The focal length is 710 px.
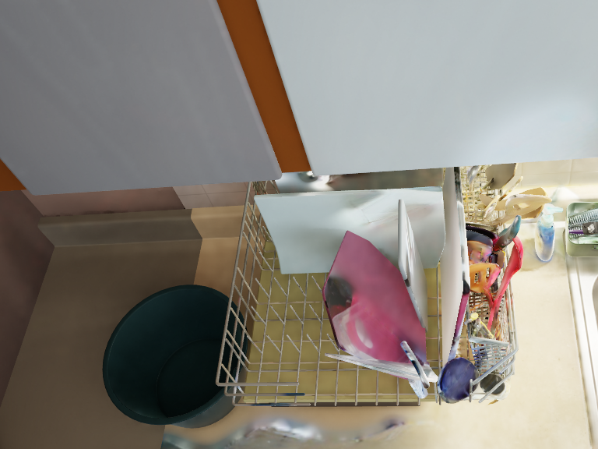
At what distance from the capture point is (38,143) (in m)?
1.151

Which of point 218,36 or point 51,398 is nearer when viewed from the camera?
point 218,36

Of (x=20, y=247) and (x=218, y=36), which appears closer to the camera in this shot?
(x=218, y=36)

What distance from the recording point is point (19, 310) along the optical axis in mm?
1820

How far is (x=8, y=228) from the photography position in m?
1.795

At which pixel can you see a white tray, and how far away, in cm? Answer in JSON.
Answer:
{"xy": [415, 269], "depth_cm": 127.7}

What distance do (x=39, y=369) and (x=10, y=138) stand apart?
810mm

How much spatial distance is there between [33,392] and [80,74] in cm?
100.1

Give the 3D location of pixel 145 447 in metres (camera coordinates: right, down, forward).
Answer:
(-0.340, 0.494, 1.585)

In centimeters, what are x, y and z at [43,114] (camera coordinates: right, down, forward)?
(-38.5, -16.6, 109.2)

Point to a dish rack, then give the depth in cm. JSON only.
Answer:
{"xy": [255, 404], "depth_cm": 134.5}

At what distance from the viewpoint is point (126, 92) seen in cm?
103.3

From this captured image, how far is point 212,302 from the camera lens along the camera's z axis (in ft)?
5.235

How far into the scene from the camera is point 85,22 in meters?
0.934

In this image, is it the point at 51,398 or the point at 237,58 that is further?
the point at 51,398

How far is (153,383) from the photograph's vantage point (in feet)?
5.436

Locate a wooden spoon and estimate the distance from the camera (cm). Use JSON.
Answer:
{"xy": [531, 204], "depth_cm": 123.1}

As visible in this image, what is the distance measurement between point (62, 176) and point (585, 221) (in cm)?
112.4

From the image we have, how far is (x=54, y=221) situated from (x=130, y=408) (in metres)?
0.650

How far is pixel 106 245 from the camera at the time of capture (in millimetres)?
1947
